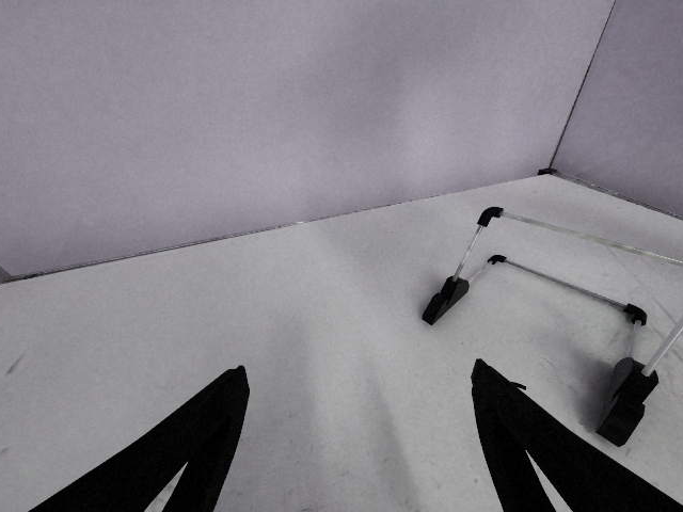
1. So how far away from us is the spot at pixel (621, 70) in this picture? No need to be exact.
About 43 centimeters.
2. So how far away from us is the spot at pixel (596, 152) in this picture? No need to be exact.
About 50 centimeters.
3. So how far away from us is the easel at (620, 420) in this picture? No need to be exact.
About 16 centimeters.
